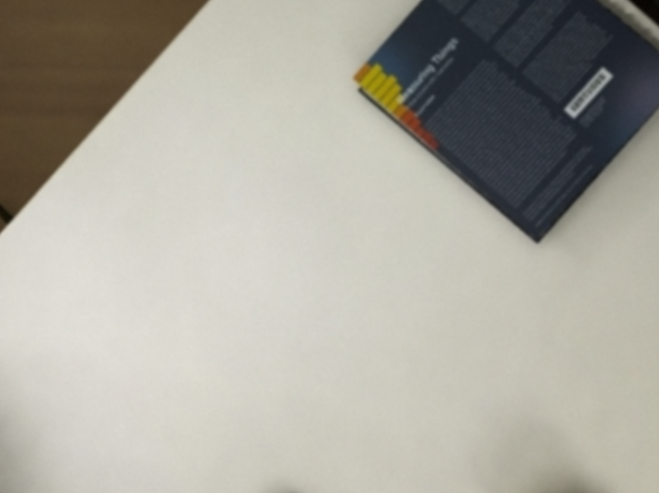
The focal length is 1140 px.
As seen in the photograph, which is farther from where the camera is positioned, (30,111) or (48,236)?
(30,111)

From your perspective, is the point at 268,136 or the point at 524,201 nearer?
the point at 524,201

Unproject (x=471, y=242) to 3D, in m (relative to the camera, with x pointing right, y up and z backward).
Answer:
(0.140, 0.004, -1.124)

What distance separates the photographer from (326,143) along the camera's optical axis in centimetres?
115.2

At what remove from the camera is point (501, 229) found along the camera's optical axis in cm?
112.1

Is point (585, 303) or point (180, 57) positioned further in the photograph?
point (180, 57)

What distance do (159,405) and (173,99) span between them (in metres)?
0.32

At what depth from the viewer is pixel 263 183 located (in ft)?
3.80

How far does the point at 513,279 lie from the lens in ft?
3.66

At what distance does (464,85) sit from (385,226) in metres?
0.16

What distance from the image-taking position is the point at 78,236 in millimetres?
1182

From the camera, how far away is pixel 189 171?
46.06 inches

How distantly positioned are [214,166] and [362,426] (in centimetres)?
30.4

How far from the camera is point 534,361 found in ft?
3.63

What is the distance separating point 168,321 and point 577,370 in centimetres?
41.2

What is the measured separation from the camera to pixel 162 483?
115.2cm

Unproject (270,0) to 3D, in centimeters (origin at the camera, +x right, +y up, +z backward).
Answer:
(-6.0, 24.9, -117.0)
